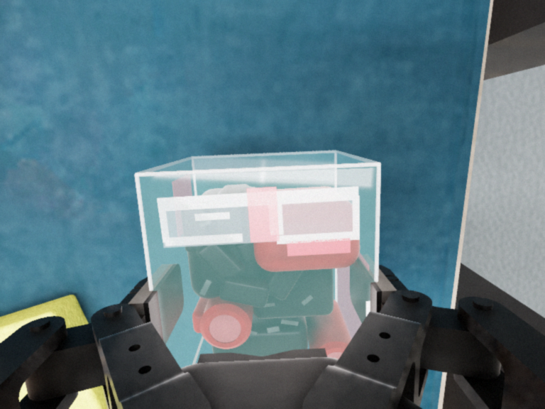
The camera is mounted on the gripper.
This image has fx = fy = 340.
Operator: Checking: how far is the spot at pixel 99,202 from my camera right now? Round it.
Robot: ~9 inches
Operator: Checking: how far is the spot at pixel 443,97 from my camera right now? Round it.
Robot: ~8 inches
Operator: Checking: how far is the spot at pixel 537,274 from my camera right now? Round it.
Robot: ~40 inches
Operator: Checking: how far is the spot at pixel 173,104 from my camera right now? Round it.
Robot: ~8 inches
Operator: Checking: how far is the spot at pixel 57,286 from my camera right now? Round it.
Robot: ~9 inches
